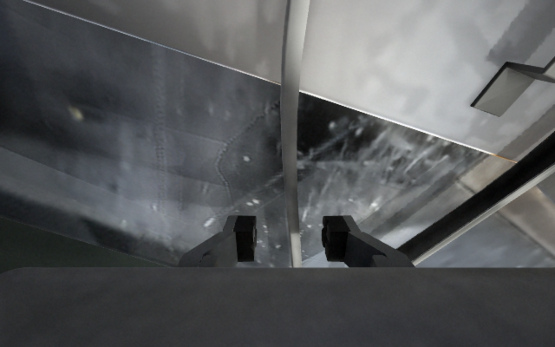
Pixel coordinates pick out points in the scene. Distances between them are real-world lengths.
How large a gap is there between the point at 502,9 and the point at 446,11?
0.066 ft

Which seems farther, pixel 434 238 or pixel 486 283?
pixel 434 238

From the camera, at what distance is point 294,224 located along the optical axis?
0.12m

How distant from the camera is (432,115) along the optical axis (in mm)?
100

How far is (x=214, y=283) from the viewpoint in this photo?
62mm

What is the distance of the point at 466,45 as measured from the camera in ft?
0.28

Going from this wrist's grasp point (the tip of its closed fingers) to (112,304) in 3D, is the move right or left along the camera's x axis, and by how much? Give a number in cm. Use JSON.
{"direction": "left", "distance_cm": 5.0}

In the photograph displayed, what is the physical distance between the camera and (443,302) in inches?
2.23

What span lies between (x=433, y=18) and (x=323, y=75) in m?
0.04

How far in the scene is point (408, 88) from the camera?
93mm

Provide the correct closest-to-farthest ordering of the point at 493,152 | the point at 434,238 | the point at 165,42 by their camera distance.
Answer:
1. the point at 165,42
2. the point at 493,152
3. the point at 434,238

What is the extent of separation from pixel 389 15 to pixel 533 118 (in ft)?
0.29

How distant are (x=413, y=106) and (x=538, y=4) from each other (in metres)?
0.05

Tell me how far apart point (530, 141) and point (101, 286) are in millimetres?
187

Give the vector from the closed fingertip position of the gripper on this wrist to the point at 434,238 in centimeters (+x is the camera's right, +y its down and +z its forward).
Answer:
(9.1, 1.1, 1.2)

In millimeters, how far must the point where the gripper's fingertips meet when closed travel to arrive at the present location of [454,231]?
97

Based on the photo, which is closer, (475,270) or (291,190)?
(475,270)

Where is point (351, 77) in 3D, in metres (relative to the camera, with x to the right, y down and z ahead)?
(0.031, -0.040, 0.091)

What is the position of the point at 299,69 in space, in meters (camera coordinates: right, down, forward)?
(0.008, -0.035, 0.074)

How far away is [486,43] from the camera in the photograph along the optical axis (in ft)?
0.28

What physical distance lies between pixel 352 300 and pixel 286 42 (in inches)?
3.10

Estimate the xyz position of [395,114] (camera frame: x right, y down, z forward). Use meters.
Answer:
(0.054, -0.027, 0.100)

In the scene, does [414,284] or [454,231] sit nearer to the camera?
[414,284]

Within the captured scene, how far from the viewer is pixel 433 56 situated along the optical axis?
0.284 feet

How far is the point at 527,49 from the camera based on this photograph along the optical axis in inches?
3.35

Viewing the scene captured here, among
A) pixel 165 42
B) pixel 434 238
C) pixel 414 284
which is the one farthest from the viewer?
pixel 434 238
